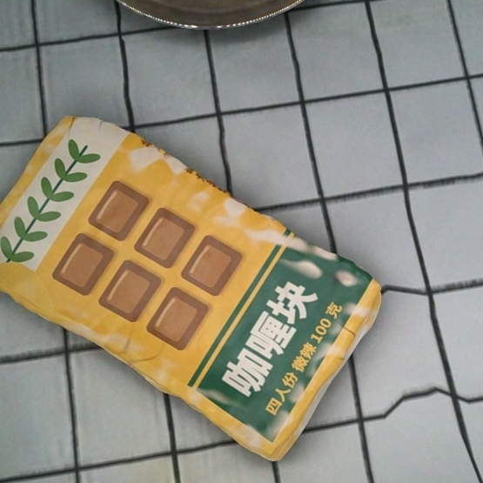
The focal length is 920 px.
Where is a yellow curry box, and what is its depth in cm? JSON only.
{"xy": [73, 217], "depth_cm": 37.4}
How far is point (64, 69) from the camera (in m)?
0.42
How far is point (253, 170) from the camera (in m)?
0.40
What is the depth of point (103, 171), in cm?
37.9
